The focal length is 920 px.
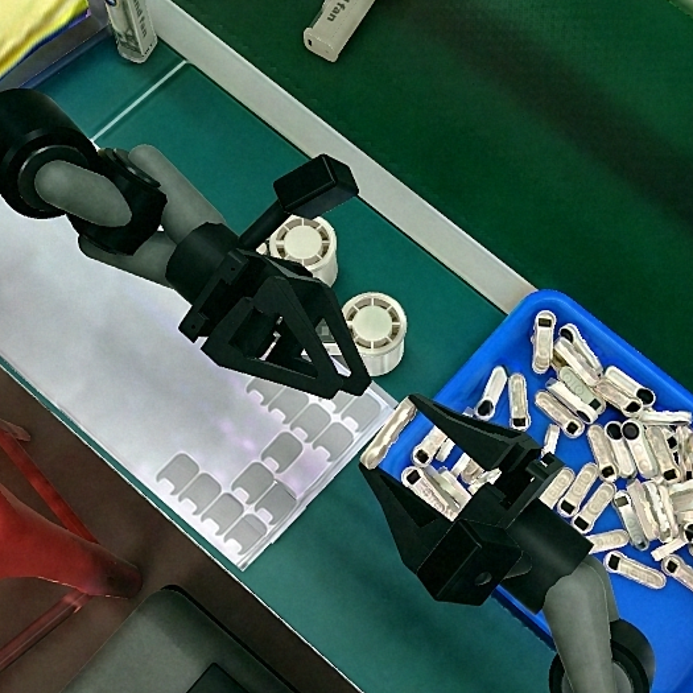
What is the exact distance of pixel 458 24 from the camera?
993 millimetres

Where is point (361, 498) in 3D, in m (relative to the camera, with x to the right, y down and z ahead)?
(0.013, 0.134, 0.800)

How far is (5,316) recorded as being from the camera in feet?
2.786

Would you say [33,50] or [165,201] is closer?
[165,201]

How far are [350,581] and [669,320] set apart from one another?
395mm

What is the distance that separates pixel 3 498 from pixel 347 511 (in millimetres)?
500

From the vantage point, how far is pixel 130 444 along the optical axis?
2.653ft

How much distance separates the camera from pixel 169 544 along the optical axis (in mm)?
1499

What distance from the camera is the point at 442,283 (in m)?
0.881

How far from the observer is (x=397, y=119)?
37.22 inches

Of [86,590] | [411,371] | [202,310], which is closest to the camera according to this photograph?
[202,310]

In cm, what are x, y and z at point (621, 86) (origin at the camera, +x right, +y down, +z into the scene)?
(29.0, -27.4, 97.2)

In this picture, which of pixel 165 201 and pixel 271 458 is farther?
pixel 271 458

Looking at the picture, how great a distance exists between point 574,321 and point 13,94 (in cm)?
50.3

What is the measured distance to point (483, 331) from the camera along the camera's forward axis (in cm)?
86.3

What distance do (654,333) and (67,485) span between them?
1.034 metres

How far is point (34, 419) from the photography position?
61.85 inches
